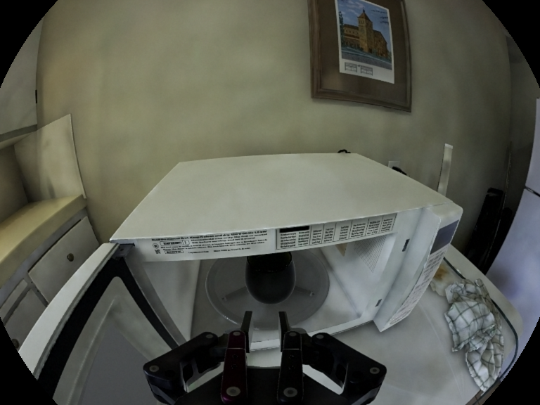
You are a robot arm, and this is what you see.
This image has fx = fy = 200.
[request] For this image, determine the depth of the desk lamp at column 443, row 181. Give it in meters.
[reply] Its depth is about 0.499 meters.
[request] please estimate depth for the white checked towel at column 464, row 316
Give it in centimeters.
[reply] Maybe 27.1 centimeters.
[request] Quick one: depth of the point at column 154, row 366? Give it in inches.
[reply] Maybe 2.8 inches.
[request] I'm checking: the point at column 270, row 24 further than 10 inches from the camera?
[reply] yep
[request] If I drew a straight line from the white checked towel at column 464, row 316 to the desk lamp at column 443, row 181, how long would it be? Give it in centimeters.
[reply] That's roughly 43.0 centimeters.
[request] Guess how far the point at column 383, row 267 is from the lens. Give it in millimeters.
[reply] 284 millimeters from the camera.
